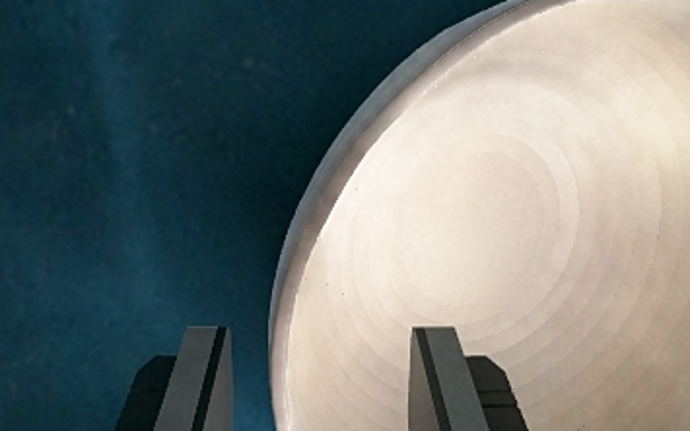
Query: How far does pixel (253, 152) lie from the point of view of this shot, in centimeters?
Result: About 19.3 centimeters.
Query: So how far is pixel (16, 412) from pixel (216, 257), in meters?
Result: About 0.054 meters.
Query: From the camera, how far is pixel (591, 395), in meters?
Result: About 0.217 meters.
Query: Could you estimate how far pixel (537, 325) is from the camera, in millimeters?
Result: About 221 millimeters.
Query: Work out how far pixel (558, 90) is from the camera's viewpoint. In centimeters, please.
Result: About 19.8 centimeters.
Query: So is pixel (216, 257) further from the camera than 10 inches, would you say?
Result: No.
